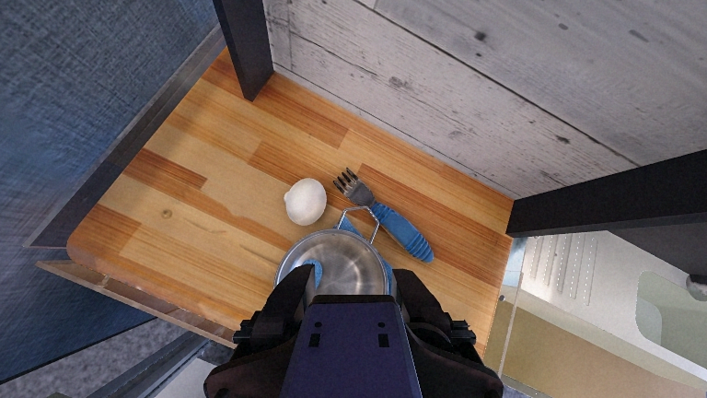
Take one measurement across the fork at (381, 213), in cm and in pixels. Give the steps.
True size ≈ 11.7 cm
Opposite edges: (350, 185), (432, 259)
Apparent size = √((432 - 350)² + (259 - 185)²) = 110 px
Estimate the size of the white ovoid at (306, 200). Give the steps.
True size ≈ 4.1 cm
Opposite edges: (288, 213), (324, 189)
Apparent size = √((324 - 288)² + (213 - 189)²) = 43 px
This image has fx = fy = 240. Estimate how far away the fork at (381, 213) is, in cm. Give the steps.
Distance from the camera = focal length × true size / apparent size = 240 × 11.7 / 110 = 25.5 cm
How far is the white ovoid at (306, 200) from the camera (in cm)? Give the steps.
Distance from the camera = focal length × true size / apparent size = 240 × 4.1 / 43 = 22.9 cm
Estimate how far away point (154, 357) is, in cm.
36.3
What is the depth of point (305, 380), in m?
0.05
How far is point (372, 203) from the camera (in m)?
0.26
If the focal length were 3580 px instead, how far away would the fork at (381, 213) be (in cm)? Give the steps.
Distance from the camera = focal length × true size / apparent size = 3580 × 11.7 / 110 = 380.8 cm
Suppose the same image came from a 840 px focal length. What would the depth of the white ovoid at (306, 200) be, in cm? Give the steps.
Distance from the camera = focal length × true size / apparent size = 840 × 4.1 / 43 = 80.1 cm
